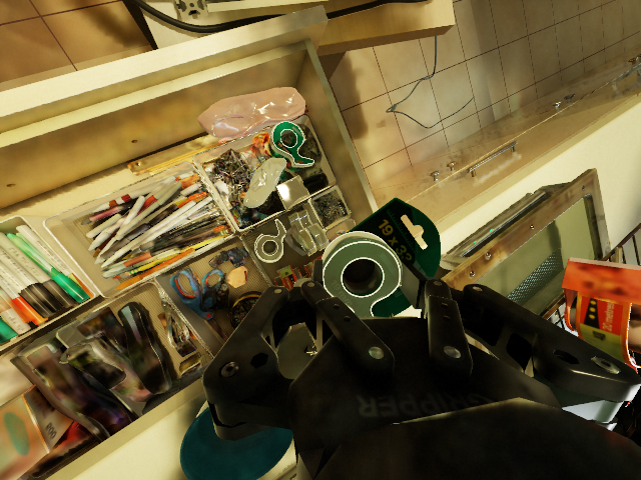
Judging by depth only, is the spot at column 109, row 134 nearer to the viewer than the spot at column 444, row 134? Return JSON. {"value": true}
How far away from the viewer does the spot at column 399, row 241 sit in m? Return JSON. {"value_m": 0.168}
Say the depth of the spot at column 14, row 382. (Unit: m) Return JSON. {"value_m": 0.312}
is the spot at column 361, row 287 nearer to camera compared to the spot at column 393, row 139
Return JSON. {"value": true}
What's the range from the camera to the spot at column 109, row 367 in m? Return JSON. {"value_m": 0.324}
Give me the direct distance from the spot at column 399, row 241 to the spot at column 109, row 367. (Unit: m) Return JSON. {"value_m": 0.482}
